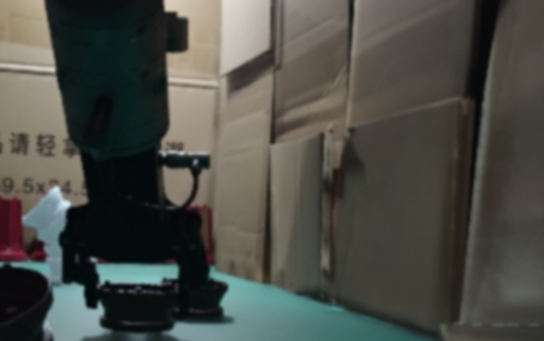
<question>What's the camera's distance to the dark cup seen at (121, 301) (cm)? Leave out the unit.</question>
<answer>42.5</answer>
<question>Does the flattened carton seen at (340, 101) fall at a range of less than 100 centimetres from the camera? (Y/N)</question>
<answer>Y.</answer>
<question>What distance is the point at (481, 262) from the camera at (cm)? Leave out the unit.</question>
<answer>48.5</answer>
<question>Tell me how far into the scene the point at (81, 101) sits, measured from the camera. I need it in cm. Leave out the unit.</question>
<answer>32.2</answer>
